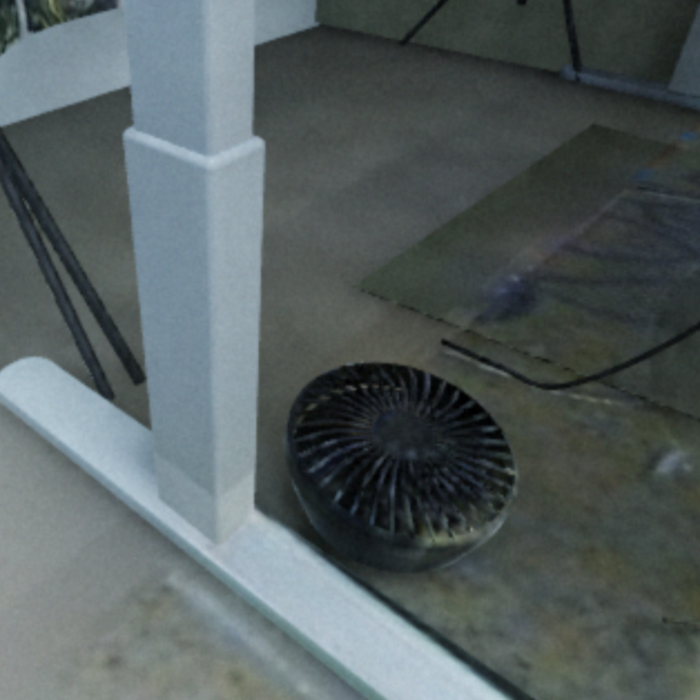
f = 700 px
So how far away from us is the floor fan at (373, 480) in this picture (cm)?
about 66.0 cm

So how far away from us is pixel (328, 638) in this picture (cm)?
about 55.7 cm

So how far away from us is pixel (253, 335) in this picture (cm)?
about 49.5 cm

So how far away from us is pixel (168, 319) in this picture (cm)?
about 47.7 cm

So how far away from us is pixel (353, 529) in this picture (cm)?
about 60.1 cm

So how far away from us is pixel (516, 594) in this picture (cm)?
about 65.8 cm

pixel (674, 179) further than 300 cm from cam
Write 1 for yes and 0 for no.
0

Please report the distance between the lens and pixel (141, 692). Use cm.
about 53.0 cm

